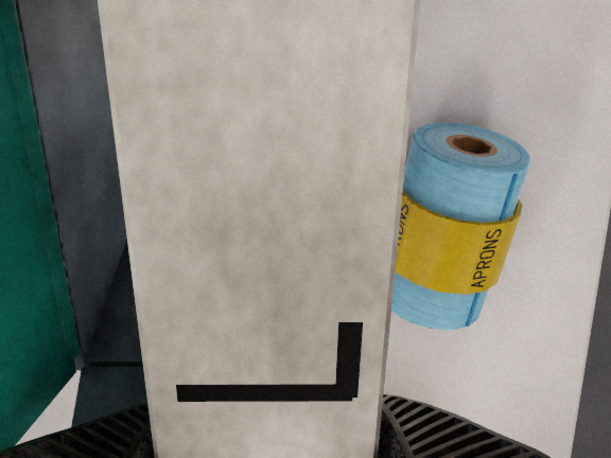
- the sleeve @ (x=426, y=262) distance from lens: 423 mm.
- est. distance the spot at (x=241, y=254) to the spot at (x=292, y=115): 25 mm.
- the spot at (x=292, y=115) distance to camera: 105 mm.
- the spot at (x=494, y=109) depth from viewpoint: 452 mm.
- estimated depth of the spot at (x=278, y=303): 122 mm.
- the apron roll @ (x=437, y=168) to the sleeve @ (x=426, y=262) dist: 57 mm.
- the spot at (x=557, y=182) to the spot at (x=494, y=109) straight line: 70 mm.
